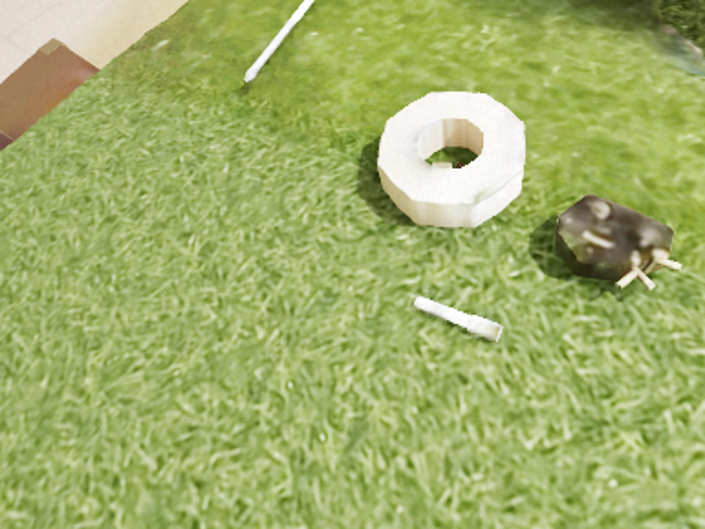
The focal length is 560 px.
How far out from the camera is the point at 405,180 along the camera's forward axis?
0.207m

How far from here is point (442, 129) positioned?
0.734 feet

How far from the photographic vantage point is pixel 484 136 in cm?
20.9

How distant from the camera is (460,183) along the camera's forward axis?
0.201m

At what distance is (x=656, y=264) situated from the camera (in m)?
0.180

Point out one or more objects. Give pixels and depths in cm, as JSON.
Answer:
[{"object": "dark block", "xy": [592, 249], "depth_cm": 18.2}, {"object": "small white cylinder", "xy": [462, 319], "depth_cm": 19.1}]

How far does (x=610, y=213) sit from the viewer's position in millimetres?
187

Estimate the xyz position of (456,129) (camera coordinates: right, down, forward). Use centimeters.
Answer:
(4.4, -5.7, 22.2)

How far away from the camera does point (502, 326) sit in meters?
0.189

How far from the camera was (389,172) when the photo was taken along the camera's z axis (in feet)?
0.690

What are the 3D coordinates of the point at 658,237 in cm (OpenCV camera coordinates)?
(10.2, -1.0, 17.9)
